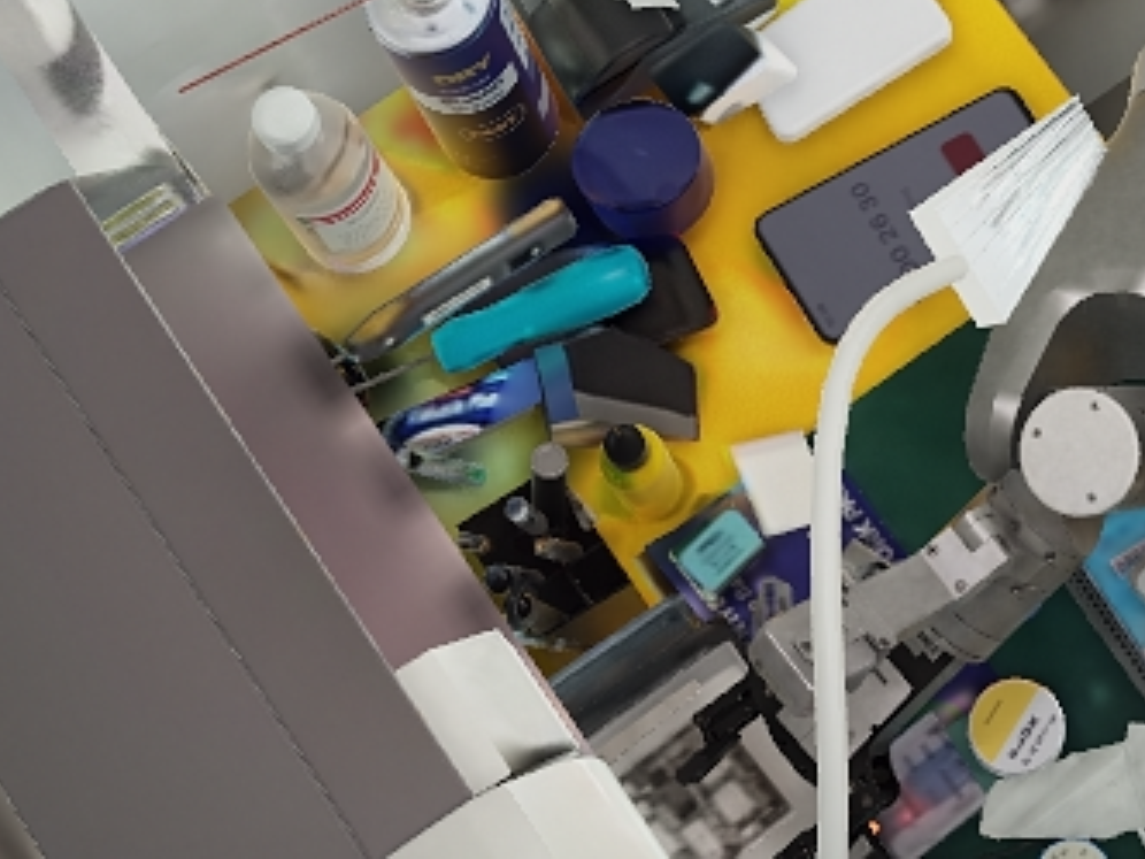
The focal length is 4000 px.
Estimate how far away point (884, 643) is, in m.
1.772
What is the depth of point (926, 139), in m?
2.131
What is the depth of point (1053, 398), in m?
1.804
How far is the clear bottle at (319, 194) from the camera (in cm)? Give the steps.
Actual size ≈ 6.0 cm
Edge pixels: (283, 219), (381, 155)
Size in the image = √((381 - 283)² + (219 - 155)²) = 117 px
Depth = focal length × actual size / size in the image = 4000 × 6.0 / 117 = 205.1 cm
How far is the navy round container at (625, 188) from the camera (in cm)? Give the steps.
Actual size ≈ 7.4 cm
Edge pixels: (573, 169), (713, 169)
Size in the image = 713 - 573 = 140 px
Depth = focal length × actual size / size in the image = 4000 × 7.4 / 140 = 211.4 cm
